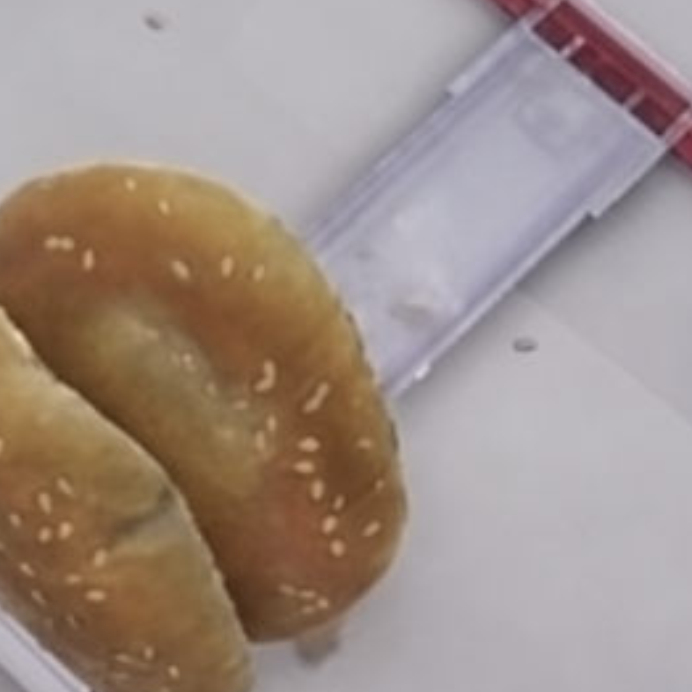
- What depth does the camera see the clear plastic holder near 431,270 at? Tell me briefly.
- The depth is 0.443 m.
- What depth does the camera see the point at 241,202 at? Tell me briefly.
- The depth is 0.360 m.
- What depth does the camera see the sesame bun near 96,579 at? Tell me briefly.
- The depth is 0.335 m.
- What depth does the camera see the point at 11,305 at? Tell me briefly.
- The depth is 0.374 m.
